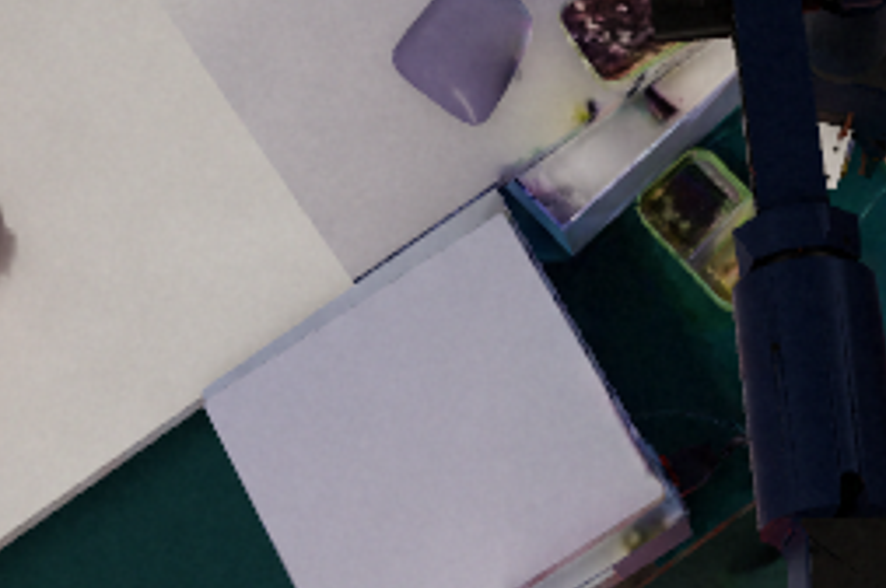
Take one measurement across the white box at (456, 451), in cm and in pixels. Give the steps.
Real size ≈ 20.3 cm
Endpoints: (285, 566), (595, 360)
Size in the image = √((595 − 285)² + (566 − 360)²) = 372 px
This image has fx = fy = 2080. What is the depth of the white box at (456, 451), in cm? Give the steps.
Depth = focal length × real size / size in the image = 2080 × 20.3 / 372 = 113.5 cm
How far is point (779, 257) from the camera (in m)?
0.851
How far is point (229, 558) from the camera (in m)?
1.276
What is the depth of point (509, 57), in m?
1.244
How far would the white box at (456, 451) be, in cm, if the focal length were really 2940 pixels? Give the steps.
Depth = focal length × real size / size in the image = 2940 × 20.3 / 372 = 160.4 cm
